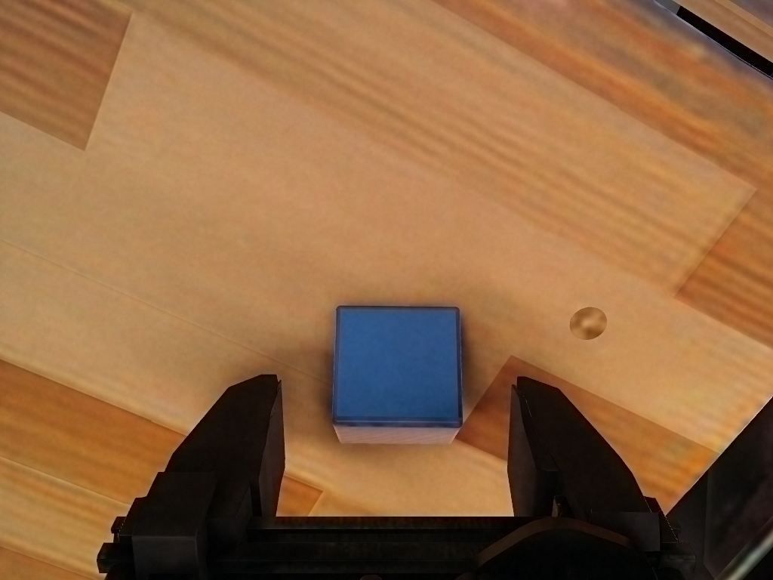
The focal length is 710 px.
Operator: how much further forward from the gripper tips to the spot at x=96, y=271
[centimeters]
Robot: 1.5 centimeters
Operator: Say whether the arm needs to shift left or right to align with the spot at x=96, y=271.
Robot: Left
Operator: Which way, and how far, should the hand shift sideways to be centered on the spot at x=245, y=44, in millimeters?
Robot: Left by 31 millimeters
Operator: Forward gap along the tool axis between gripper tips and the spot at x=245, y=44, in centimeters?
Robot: 1.4 centimeters
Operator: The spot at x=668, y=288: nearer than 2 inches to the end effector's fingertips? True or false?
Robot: False
